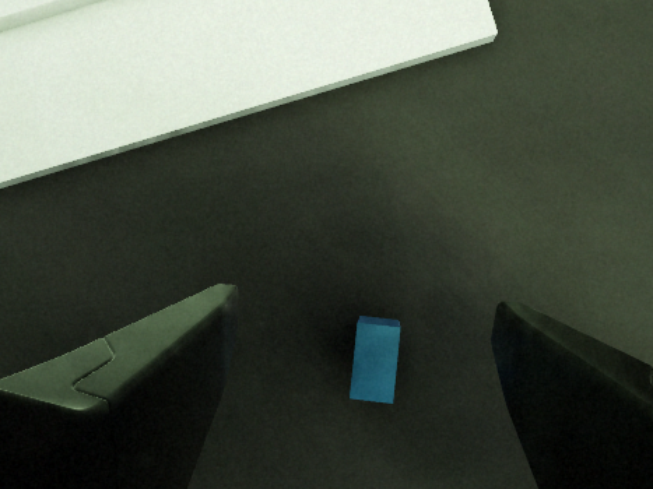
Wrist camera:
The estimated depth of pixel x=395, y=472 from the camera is seventeen centimetres.
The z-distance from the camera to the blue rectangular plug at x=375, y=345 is fifteen centimetres.
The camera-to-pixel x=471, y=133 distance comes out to seventeen centimetres.
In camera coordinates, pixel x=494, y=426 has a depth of seventeen centimetres.
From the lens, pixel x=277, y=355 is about eighteen centimetres away.
